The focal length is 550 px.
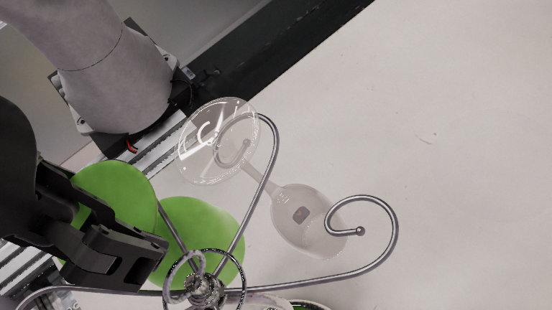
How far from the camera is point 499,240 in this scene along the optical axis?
643 mm

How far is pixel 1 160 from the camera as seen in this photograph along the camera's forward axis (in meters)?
0.21

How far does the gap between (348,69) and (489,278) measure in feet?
1.16

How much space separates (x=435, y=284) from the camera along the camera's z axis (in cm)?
63.5

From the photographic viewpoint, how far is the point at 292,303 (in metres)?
0.64

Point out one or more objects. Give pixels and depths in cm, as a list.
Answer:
- wine glass rack [213, 290]: 34.0 cm
- clear wine glass [219, 135]: 38.4 cm

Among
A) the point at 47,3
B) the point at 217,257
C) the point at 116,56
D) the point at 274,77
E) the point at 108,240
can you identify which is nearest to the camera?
the point at 108,240

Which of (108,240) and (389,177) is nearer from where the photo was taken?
(108,240)

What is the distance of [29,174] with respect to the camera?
0.23 metres

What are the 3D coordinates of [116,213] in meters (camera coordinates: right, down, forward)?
(-0.101, 0.037, 0.346)

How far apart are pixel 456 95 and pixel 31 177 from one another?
632 millimetres

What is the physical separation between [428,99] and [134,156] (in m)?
0.44

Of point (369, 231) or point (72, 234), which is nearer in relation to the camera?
point (72, 234)

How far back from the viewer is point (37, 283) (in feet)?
2.63

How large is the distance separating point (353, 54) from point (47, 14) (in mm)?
427

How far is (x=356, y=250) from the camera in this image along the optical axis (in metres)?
0.68

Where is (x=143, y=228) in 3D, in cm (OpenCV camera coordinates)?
(-8.1, 4.5, 33.4)

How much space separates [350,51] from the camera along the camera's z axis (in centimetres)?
82.4
